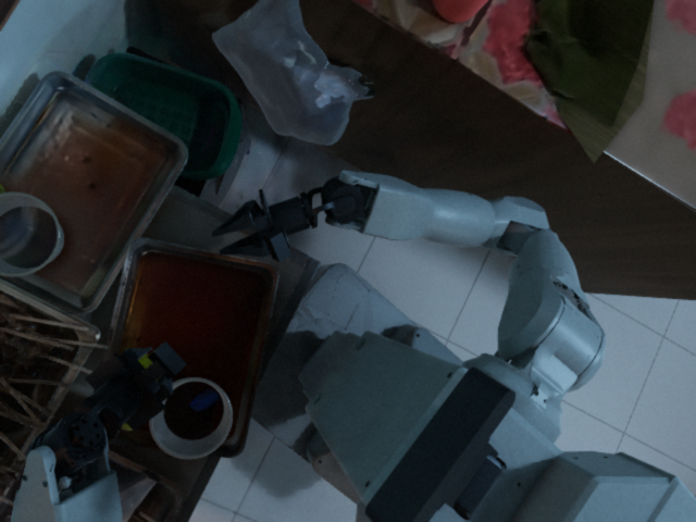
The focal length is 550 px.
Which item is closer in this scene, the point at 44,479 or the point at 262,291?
the point at 44,479

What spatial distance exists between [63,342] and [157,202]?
28.1 centimetres

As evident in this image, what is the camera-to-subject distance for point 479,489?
53.4 centimetres

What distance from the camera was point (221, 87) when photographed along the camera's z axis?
3.837 feet

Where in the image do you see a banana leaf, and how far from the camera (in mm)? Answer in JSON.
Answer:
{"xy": [604, 81], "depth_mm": 999}

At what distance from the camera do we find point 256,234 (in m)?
0.948

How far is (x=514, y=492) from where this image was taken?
62.1cm

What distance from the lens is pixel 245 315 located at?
105.0cm

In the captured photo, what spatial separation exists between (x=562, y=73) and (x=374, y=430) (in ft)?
2.330

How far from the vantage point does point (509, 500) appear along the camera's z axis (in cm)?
62.0

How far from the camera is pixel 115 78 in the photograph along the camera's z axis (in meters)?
1.176

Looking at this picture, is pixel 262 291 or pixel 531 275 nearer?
pixel 531 275

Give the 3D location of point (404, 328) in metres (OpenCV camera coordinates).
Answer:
(0.161, 0.195, 1.582)

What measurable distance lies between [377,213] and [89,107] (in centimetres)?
56.3

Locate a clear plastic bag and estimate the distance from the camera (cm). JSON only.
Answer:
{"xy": [320, 116], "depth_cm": 120.5}

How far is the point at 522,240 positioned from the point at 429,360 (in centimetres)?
49.0

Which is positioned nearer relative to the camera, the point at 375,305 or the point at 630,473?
the point at 630,473

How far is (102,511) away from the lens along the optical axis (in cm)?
65.9

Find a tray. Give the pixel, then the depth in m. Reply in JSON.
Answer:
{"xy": [87, 336], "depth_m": 0.905}

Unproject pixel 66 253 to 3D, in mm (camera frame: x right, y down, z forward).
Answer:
(-504, -13, 988)

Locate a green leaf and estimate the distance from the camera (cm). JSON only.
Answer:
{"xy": [591, 131], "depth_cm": 99.6}
